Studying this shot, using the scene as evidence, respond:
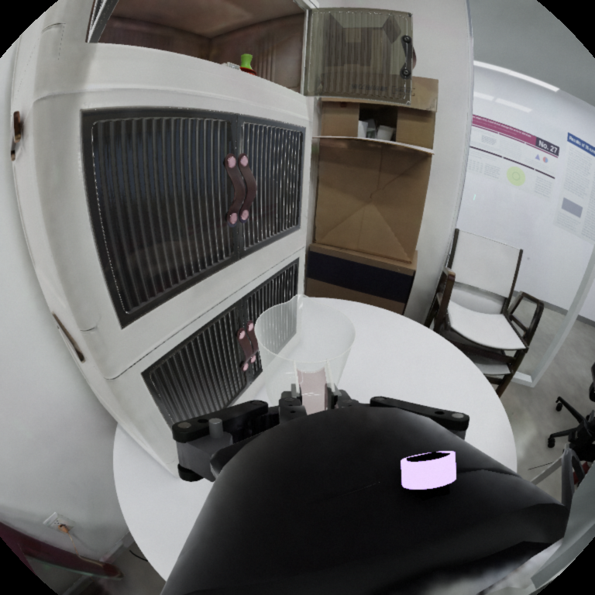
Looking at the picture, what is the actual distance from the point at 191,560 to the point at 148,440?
359 mm

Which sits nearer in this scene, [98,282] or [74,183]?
[74,183]

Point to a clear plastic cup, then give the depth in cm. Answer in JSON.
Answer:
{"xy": [300, 346], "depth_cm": 26.7}

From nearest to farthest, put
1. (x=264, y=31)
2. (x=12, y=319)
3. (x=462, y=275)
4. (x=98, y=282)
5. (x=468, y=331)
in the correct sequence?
(x=98, y=282) < (x=12, y=319) < (x=264, y=31) < (x=468, y=331) < (x=462, y=275)

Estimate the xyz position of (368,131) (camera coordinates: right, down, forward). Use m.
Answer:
(0.349, -0.817, 1.083)

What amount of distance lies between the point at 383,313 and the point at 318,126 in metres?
0.94

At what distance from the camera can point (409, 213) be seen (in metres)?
1.08

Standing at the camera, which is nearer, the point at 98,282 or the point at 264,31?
the point at 98,282

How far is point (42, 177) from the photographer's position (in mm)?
112

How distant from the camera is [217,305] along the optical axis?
350 millimetres

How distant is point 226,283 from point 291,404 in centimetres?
25.4

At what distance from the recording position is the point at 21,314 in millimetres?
295

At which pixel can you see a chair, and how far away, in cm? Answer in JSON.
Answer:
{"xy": [496, 274], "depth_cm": 122.2}

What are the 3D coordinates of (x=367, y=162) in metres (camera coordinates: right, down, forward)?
(0.318, -0.614, 1.058)

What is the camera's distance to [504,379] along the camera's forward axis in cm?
101.0

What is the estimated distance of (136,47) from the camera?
0.397ft

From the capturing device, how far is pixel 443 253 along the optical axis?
54.28 inches

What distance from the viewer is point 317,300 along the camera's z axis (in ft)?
2.91

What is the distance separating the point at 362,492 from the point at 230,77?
36.0 cm

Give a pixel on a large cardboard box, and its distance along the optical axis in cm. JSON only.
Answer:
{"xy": [352, 214], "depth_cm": 123.1}
